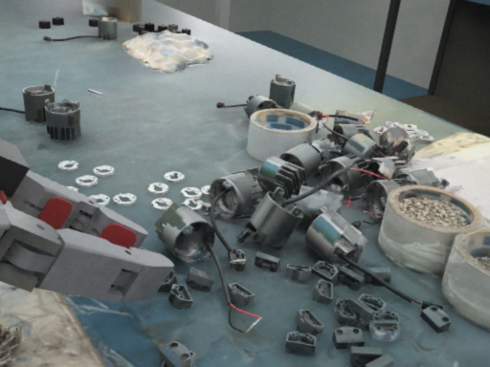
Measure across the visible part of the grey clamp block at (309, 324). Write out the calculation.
Actual size ≈ 2.4 cm
Opposite edges: (297, 312), (318, 333)
Size in the image = sqrt((318 - 297)^2 + (333 - 312)^2) = 30 px
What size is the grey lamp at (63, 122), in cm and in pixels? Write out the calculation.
Actual size ≈ 5.8 cm
Opposite edges: (63, 100), (63, 140)
Size in the image = 140 - 100 = 40 px
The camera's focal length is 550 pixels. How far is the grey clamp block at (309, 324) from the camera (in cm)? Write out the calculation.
Distance from the camera = focal length * actual size / size in the image = 550 * 2.4 / 30 = 44.0 cm
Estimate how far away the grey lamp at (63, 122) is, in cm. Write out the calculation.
Distance from the camera = focal length * actual size / size in the image = 550 * 5.8 / 40 = 79.8 cm
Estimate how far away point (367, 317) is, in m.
0.461
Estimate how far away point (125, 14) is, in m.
1.453
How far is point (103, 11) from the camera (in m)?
1.474
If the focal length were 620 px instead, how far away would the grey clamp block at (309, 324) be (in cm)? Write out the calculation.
Distance from the camera = focal length * actual size / size in the image = 620 * 2.4 / 30 = 49.6 cm
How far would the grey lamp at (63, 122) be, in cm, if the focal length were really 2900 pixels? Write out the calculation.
Distance from the camera = focal length * actual size / size in the image = 2900 * 5.8 / 40 = 420.5 cm
